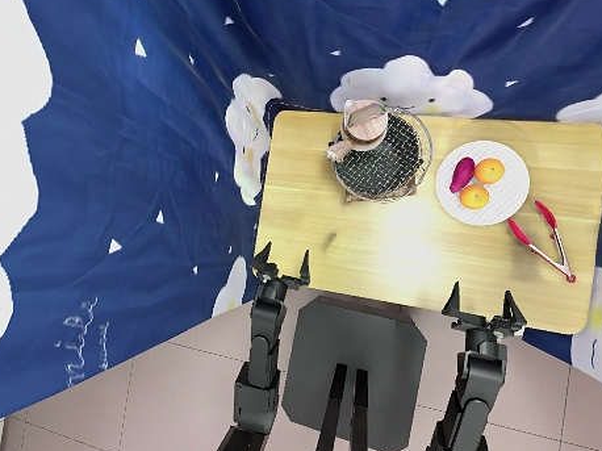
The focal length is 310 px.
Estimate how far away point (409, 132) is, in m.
0.846
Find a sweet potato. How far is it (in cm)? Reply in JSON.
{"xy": [465, 166], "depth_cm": 88.9}
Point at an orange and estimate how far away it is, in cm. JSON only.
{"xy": [492, 166], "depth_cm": 86.8}
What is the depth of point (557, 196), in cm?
88.4
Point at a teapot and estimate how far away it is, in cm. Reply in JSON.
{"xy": [346, 146], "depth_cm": 77.7}
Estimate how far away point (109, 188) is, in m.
0.455
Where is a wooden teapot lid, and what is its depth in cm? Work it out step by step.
Position in the image: (373, 117)
Edge pixels: (366, 99), (366, 141)
Size in the image = 141 − 99 = 42 px
True size ≈ 10.0 cm
Distance = focal length × true size / size in the image = 310 × 10.0 / 42 = 73.8 cm
